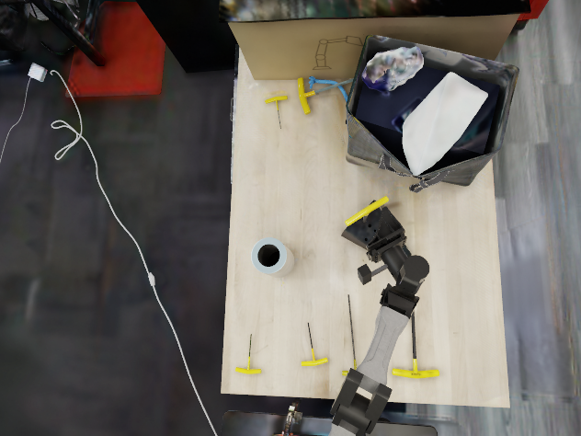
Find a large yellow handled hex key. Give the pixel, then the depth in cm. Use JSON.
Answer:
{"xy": [303, 103], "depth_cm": 144.2}

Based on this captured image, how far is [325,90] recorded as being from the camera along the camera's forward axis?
1.46 m

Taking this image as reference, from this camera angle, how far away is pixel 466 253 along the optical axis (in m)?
1.28

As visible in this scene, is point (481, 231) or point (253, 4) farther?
point (481, 231)

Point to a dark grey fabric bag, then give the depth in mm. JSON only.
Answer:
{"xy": [391, 63], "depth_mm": 1090}

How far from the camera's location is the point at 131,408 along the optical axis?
2205 millimetres

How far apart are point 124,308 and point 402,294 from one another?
1735 mm

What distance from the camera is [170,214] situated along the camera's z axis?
7.854 ft

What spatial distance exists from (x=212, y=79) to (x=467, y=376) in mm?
2037

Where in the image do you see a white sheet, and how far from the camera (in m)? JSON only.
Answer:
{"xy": [425, 127], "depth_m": 1.064}

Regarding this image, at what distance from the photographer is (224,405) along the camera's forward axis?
7.027 feet

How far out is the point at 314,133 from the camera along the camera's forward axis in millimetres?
1433

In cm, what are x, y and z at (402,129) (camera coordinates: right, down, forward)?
(29.1, -23.1, 113.9)

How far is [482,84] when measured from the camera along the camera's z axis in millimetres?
1136

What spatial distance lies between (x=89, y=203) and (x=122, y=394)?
104.5 centimetres

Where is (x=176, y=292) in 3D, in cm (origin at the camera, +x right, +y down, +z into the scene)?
(-59.4, 38.7, 229.7)

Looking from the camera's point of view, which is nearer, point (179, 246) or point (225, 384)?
point (225, 384)

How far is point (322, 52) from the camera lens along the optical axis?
1.32 metres

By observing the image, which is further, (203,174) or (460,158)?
(203,174)

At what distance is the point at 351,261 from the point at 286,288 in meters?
0.21
